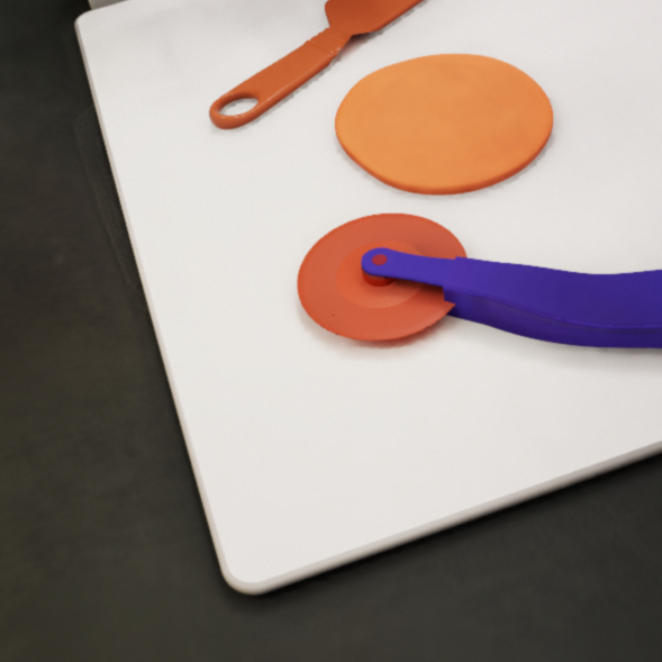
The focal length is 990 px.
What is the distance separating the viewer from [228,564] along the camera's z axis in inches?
11.23

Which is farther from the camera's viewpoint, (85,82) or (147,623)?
(85,82)

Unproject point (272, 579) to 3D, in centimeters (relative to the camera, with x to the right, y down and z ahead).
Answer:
(-1.6, 6.9, 28.0)

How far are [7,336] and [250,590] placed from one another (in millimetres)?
152

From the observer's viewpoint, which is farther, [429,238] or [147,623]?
[429,238]

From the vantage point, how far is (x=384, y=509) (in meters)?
0.290

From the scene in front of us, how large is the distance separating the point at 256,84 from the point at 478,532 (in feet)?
0.779

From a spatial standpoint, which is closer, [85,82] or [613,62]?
[613,62]

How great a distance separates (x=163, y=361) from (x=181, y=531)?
0.066 metres

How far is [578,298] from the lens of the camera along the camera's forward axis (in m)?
0.315

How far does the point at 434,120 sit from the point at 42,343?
0.579 feet

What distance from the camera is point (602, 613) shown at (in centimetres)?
26.7

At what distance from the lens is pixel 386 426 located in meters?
0.309

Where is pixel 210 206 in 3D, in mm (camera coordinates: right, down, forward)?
(-49, -50, 395)

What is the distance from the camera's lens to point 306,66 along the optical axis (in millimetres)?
442

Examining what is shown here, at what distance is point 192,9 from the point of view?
504 millimetres

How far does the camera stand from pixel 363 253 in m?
0.352
